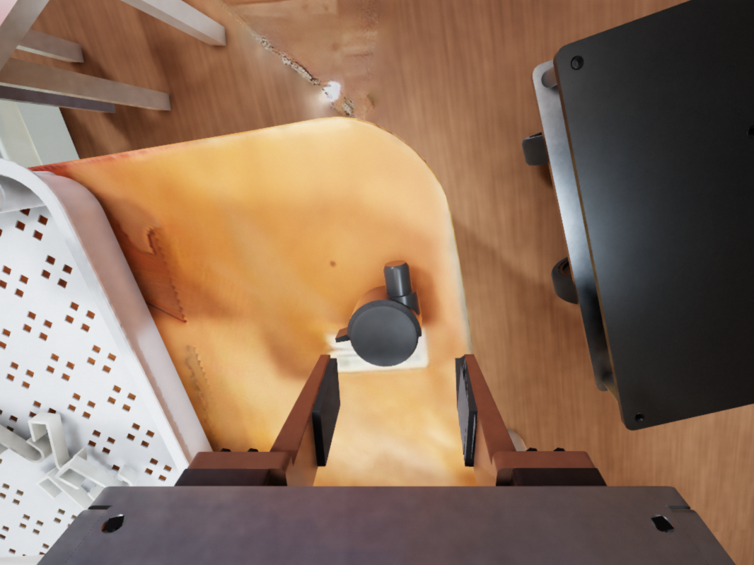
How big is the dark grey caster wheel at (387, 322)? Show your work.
Real size: about 4.5 cm
Edges: (364, 359), (412, 286)
Apparent size = sqrt((412 - 364)^2 + (359 - 286)^2) = 87 px
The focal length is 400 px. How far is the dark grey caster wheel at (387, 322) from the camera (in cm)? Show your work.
Depth = focal length * real size / apparent size = 400 * 4.5 / 87 = 20.7 cm
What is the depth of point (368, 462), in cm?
25.8
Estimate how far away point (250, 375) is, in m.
0.241
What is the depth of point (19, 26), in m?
0.378
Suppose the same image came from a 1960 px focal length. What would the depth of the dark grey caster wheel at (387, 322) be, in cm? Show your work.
Depth = focal length * real size / apparent size = 1960 * 4.5 / 87 = 101.4 cm
